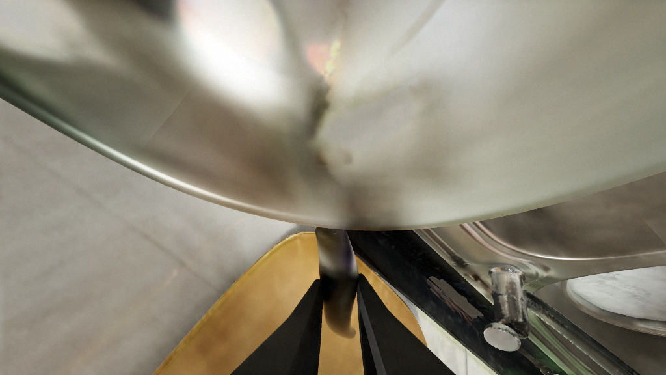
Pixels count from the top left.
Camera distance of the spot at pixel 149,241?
Seen from the camera, the spot at pixel 149,241 lies at a depth of 217 millimeters.
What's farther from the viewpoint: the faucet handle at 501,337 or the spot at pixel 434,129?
Between the spot at pixel 434,129 and the faucet handle at 501,337, the one that lies farther from the camera is the faucet handle at 501,337.
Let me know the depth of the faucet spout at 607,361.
Relative to the camera, the faucet spout at 607,361 sits at a depth of 240 millimeters.
